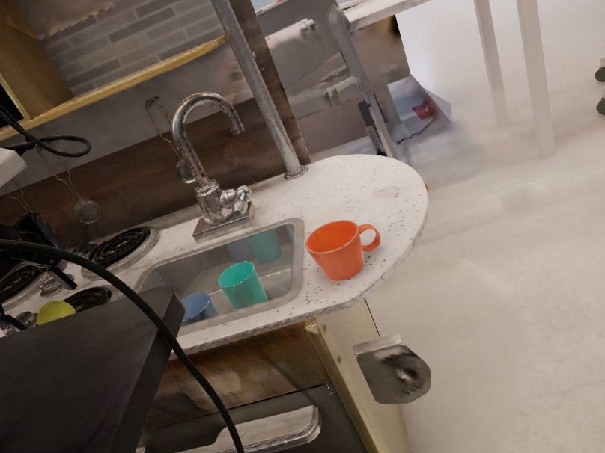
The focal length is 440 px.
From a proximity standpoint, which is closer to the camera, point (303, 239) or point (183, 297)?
point (303, 239)

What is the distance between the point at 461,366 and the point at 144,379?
35.59 inches

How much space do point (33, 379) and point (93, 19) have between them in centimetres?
56.3

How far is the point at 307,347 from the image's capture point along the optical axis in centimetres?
46.5

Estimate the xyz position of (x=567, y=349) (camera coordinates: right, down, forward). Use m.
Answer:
(0.552, 0.255, 0.925)

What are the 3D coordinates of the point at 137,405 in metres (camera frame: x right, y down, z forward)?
(-0.078, 0.085, 0.216)

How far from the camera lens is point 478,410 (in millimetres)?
890

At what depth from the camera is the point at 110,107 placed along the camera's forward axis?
0.701 metres

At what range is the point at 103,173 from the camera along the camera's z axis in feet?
2.579

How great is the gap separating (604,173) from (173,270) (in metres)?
1.349

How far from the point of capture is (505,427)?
84.5cm

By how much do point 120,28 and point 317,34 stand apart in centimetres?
77.5

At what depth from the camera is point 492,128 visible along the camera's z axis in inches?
75.05

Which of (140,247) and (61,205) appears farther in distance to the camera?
(61,205)

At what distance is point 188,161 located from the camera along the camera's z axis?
619 mm

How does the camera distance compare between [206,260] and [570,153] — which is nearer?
[206,260]

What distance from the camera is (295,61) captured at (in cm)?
134.2
